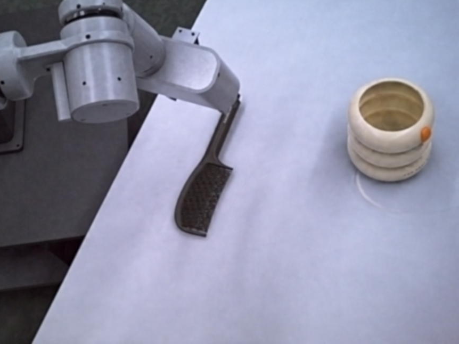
Input: What's the grasp width for the cream ribbed cup at (384, 112)? In mm, please. Tell me briefly.
Output: It measures about 104 mm.
Input: How far is it from the dark brown comb at (191, 198) over to the cream ribbed cup at (384, 112)? In mm, please. Tell me briefly.
Output: Approximately 276 mm.
